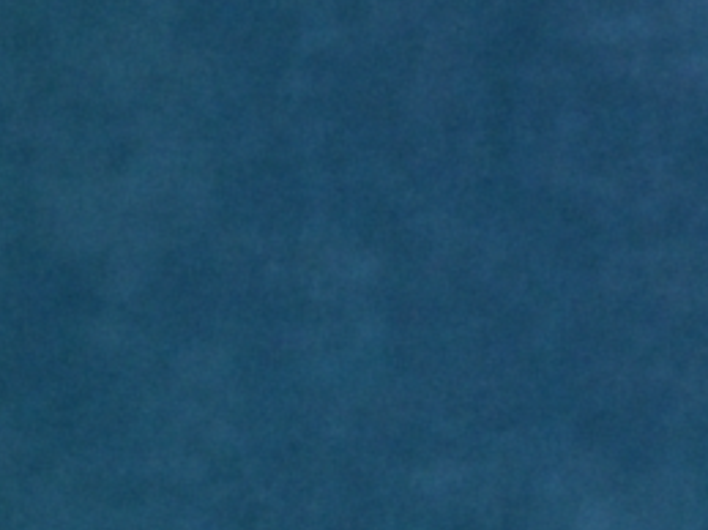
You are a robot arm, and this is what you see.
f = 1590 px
Estimate how far pixel <441, 214> lies from pixel <594, 427> in the physical scene.
1) 58 mm 2) 142 mm 3) 91 mm
Answer: 1
Estimate how far pixel <425, 463> lies from pixel <635, 528> in the physical scene.
1) 50 mm 2) 105 mm 3) 223 mm
Answer: 1
Estimate how far pixel <329, 252> lies from pixel <646, 239> in the physical scene.
1) 70 mm 2) 27 mm 3) 16 mm 4) 43 mm
Answer: 1
Give the depth of pixel <646, 239> relative to the camera.
1) 768 mm 2) 350 mm
Answer: 2
For this image, determine the depth of pixel <594, 427>.
1) 43 mm 2) 351 mm 3) 87 mm 4) 174 mm
Answer: 2
distance from camera to pixel <441, 214>?
1) 653 mm 2) 195 mm 3) 1194 mm 4) 357 mm
Answer: 4
Looking at this photo, what's the depth of pixel <425, 463>?
1) 357 mm 2) 185 mm
Answer: 1
Guess how far pixel <329, 252> is from the lens.
1) 360 mm 2) 249 mm 3) 752 mm 4) 521 mm
Answer: 1
